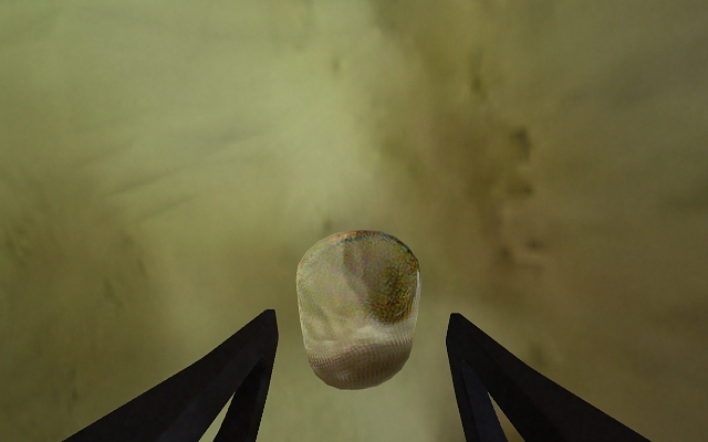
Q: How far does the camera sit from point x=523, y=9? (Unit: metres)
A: About 0.104 metres.
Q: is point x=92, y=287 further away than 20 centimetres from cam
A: No.
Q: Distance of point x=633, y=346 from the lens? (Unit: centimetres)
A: About 8.5 centimetres.
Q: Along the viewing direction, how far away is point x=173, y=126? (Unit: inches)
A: About 4.8 inches.
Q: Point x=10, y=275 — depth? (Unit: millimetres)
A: About 135 millimetres.
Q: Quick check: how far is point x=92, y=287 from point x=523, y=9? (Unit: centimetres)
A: About 20.1 centimetres.
